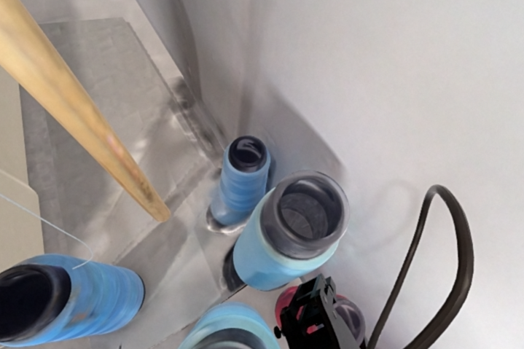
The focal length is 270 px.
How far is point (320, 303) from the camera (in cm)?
13.7
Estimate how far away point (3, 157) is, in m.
0.261
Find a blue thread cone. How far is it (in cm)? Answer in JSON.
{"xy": [2, 308], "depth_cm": 13.7}
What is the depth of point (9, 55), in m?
0.081
